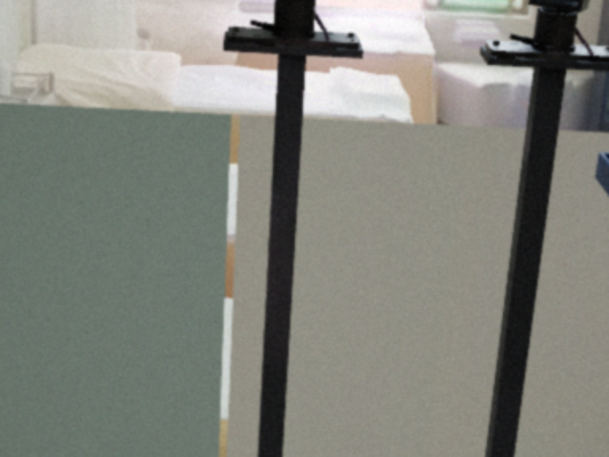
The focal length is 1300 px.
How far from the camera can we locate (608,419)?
2700 mm

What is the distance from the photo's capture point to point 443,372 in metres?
2.649

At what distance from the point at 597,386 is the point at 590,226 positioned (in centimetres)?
35.8

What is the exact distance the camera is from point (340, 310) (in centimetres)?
259.3

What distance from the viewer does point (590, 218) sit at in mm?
2538

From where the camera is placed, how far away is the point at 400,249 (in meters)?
2.551

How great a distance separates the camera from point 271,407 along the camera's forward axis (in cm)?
218.9

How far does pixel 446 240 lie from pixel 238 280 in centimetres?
41.7

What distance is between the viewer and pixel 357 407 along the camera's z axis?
2.672 m

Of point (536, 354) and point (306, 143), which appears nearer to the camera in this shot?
point (306, 143)

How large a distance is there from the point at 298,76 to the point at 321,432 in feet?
3.159

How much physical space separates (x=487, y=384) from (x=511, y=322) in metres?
0.547

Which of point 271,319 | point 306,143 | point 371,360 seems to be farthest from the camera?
point 371,360

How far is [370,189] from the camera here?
2.504 metres

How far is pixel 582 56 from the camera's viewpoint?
1973 millimetres

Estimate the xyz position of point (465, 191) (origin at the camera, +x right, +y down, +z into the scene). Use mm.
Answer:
(312, -72, 2511)

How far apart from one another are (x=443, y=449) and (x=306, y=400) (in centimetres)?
31.3

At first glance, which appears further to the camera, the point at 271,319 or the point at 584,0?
the point at 271,319

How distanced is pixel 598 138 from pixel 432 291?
1.442ft

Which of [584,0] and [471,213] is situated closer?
[584,0]

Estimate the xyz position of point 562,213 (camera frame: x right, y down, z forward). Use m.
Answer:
(0.504, -0.030, 2.533)

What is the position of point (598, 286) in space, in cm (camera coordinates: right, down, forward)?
(59.0, 11.6, 259.1)

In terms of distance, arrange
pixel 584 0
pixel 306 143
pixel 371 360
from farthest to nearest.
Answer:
pixel 371 360 > pixel 306 143 > pixel 584 0
